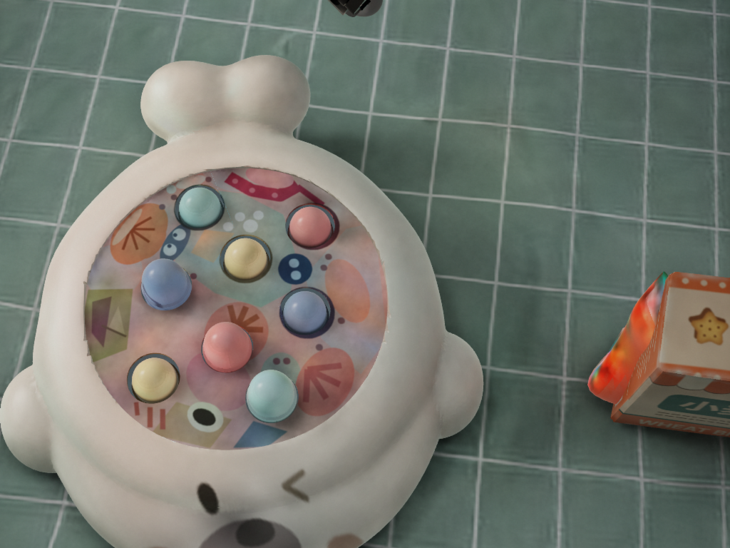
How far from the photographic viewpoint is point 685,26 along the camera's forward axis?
0.60 meters

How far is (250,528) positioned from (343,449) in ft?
0.17

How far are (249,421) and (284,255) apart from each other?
0.08 m

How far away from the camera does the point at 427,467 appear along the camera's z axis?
0.49 metres

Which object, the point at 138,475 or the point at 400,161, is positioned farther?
the point at 400,161

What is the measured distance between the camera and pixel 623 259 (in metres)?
0.54

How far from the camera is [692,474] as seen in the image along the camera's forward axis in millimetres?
486

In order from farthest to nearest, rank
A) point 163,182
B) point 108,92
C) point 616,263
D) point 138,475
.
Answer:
point 108,92 > point 616,263 > point 163,182 > point 138,475

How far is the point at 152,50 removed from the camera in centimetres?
58.0

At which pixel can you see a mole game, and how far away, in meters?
[250, 332], 0.465 meters

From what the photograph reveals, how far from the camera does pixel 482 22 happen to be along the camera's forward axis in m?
0.59

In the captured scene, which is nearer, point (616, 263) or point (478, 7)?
point (616, 263)

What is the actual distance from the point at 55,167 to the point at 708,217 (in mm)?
355

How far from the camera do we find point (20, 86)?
1.867ft

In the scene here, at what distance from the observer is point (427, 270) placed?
0.49 metres

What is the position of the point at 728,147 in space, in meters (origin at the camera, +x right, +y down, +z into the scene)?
(0.202, -0.070, 0.564)

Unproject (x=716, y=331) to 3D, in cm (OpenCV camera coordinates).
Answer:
(14.9, 2.4, 43.0)

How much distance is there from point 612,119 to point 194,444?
29.6 cm
